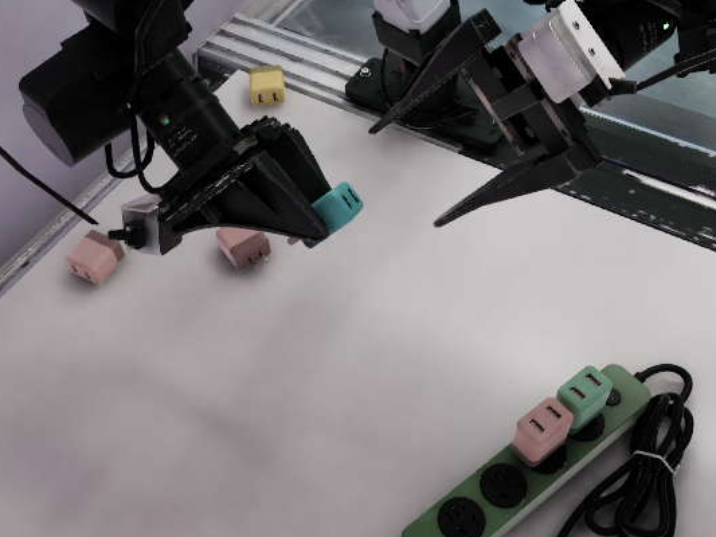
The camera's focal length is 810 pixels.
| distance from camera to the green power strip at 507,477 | 652 millimetres. |
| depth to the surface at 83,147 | 576 millimetres. |
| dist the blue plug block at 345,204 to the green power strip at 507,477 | 255 millimetres. |
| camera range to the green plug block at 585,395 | 643 millimetres. |
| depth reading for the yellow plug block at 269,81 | 972 millimetres. |
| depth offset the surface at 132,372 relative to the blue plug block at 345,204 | 163 millimetres. |
